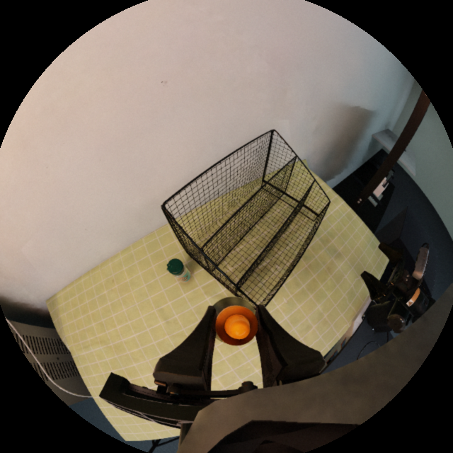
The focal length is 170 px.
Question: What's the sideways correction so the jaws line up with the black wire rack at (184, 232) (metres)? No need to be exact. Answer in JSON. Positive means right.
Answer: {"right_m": -0.07}

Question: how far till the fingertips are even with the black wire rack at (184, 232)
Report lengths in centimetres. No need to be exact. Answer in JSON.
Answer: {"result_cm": 14}

